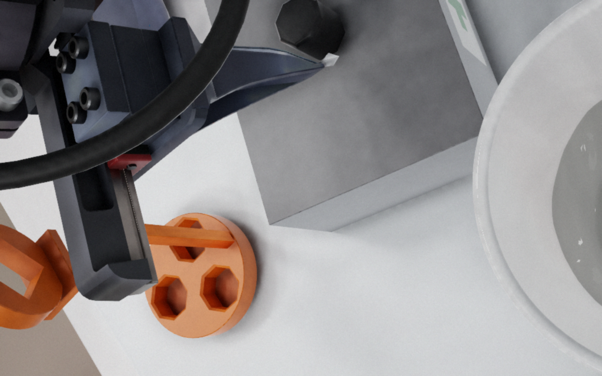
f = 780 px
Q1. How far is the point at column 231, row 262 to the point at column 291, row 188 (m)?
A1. approx. 0.067 m

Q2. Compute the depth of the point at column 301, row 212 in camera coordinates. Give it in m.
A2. approx. 0.274 m

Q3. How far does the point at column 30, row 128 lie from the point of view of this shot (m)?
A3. approx. 0.497 m

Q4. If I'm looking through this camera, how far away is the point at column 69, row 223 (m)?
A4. approx. 0.184 m

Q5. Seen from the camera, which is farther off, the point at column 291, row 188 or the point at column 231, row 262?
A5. the point at column 231, row 262

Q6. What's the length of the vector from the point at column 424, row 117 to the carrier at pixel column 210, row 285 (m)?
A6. approx. 0.134 m

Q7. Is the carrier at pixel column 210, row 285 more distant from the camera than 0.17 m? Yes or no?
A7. yes

